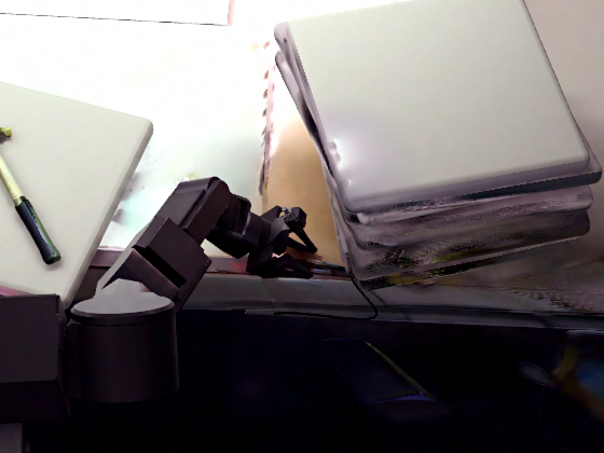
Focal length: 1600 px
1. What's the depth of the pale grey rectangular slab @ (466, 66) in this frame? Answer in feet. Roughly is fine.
8 feet
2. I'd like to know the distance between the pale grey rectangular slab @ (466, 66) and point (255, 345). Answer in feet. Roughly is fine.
3 feet
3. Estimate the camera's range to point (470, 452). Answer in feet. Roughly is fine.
10 feet
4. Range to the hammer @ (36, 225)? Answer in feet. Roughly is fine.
8 feet
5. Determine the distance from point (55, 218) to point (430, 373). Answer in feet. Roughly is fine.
3 feet
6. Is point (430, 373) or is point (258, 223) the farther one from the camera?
Point (430, 373)
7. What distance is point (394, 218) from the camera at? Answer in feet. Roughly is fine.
8 feet
